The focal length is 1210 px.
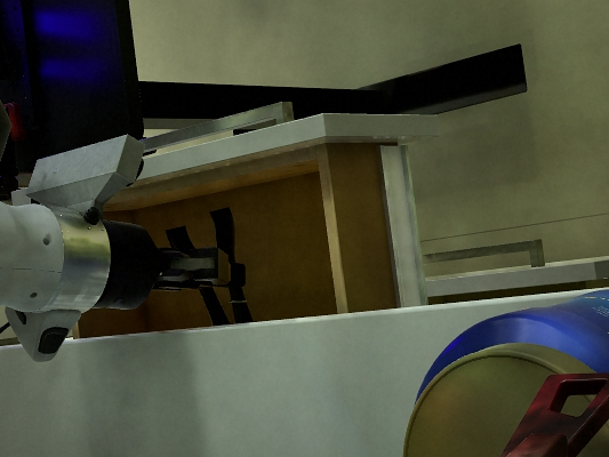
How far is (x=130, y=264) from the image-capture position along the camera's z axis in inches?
39.56

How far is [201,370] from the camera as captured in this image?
1.023 metres

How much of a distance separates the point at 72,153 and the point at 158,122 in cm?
60.9

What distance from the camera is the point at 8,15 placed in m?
1.366

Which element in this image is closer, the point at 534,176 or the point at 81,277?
the point at 81,277

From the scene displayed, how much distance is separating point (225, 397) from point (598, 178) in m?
0.870

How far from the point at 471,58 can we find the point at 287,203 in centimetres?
75.3

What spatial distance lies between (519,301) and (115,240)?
0.362 meters

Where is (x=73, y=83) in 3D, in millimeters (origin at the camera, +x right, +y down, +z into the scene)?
(-249, -156, 1308)

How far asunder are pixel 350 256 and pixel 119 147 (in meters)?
0.212

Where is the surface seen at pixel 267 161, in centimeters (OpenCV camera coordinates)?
(-3.2, -5.9, 105.7)

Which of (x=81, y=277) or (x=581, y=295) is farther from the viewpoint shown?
(x=81, y=277)

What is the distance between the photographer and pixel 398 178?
3.510 ft

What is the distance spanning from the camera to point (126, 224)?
3.388 ft

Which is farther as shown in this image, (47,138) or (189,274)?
(47,138)

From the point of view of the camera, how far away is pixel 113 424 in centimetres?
111.0

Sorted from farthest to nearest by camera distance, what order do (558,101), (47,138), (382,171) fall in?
1. (558,101)
2. (47,138)
3. (382,171)

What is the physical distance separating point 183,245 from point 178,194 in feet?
0.194

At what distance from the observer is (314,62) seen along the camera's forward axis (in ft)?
6.748

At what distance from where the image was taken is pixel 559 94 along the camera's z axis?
1733mm

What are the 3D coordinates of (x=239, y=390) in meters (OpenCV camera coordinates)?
(-0.054, 0.133, 0.992)

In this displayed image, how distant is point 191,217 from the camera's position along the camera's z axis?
1.268 meters

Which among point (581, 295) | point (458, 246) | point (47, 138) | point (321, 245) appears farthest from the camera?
point (458, 246)
